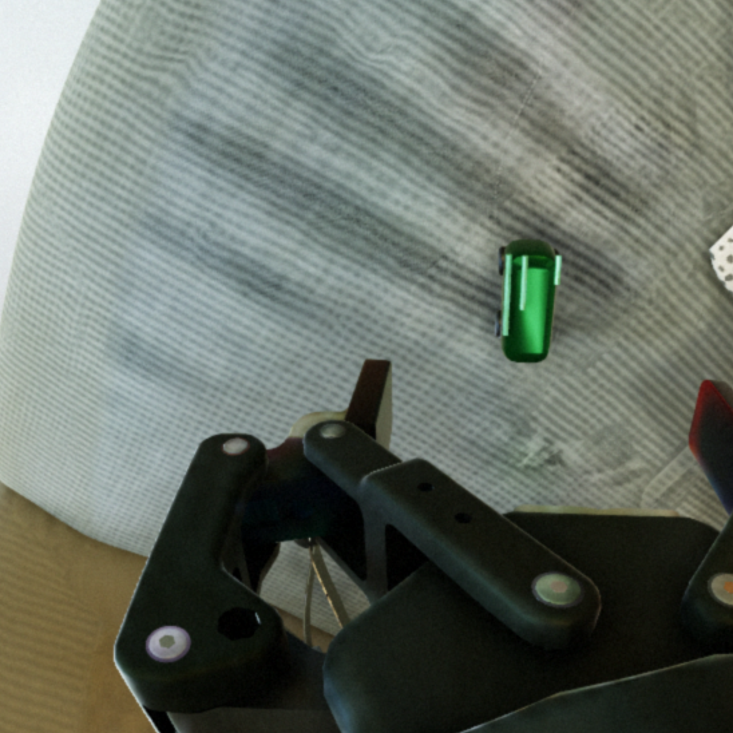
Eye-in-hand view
If I wanted my jaws lined up with the surface at (601, 209), how far would I slide sideways?
(A) left: 0.043 m (B) right: 0.043 m
Answer: (B)
What left-right shift would put the TCP in line with the surface at (254, 242)?
(A) left: 0.125 m (B) right: 0.125 m
Answer: (A)
How far forward must the end effector still travel before its fingertips draw level with the green toy?
(A) 0.053 m (B) 0.180 m (C) 0.097 m
Answer: (C)
Work out how far the gripper fingertips are from the surface at (562, 95).
(A) 0.068 m (B) 0.147 m (C) 0.702 m (D) 0.322 m
Answer: (B)
how far till the fingertips are even with the surface at (254, 242)
(A) 0.123 m (B) 0.058 m
Answer: (A)
